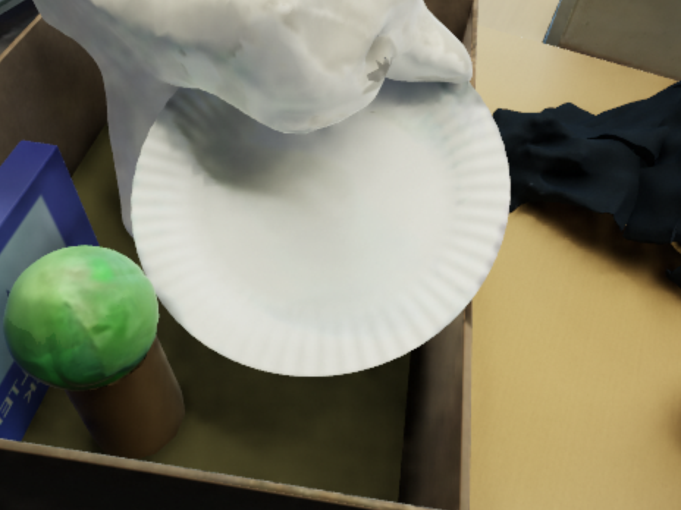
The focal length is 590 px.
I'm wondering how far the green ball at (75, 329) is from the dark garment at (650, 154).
614 mm
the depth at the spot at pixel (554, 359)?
617 mm
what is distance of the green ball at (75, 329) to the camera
288 mm
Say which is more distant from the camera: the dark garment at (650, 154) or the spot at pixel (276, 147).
The dark garment at (650, 154)
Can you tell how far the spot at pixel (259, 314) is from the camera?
343 mm
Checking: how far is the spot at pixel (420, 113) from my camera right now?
370 mm
